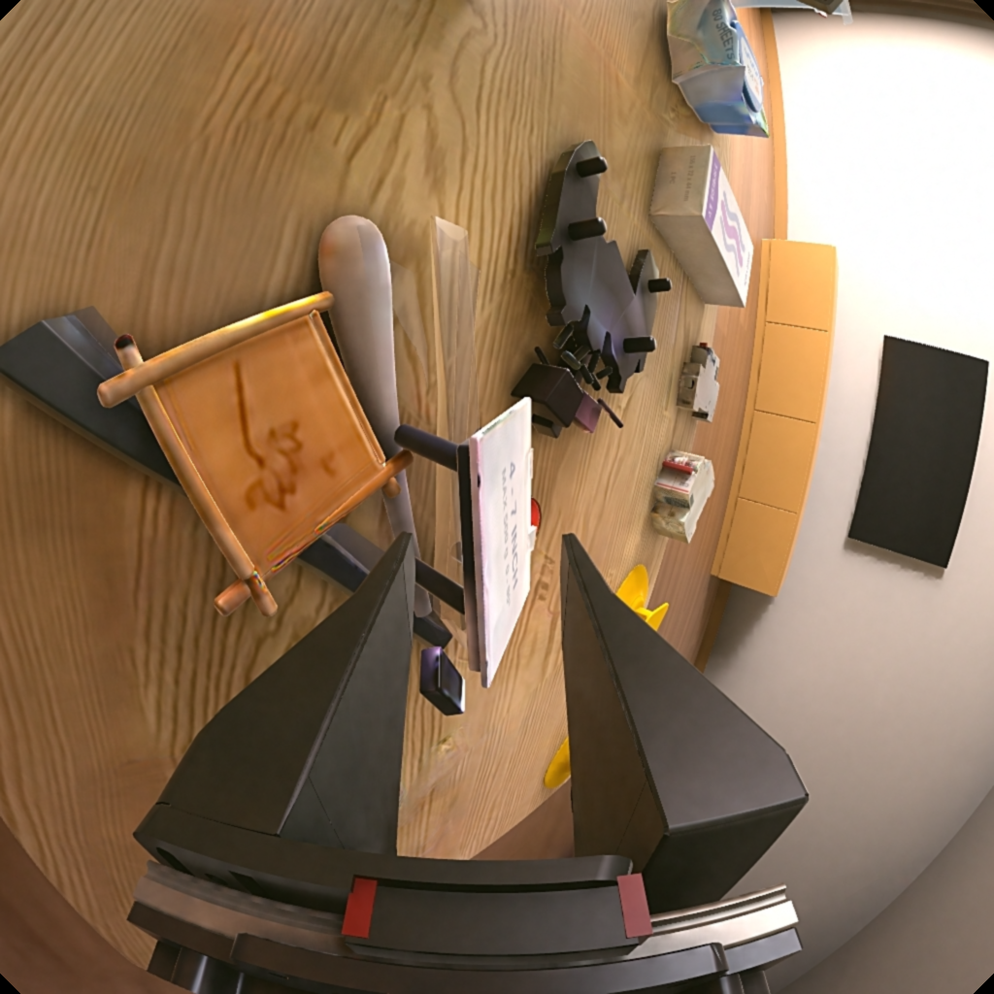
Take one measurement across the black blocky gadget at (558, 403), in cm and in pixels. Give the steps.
Actual size: about 3.3 cm
Opposite edges: (532, 425), (579, 386)
Apparent size = sqrt((579 - 532)^2 + (425 - 386)^2) = 61 px
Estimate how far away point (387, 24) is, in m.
0.122
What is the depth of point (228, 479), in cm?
11.5
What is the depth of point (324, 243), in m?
0.136
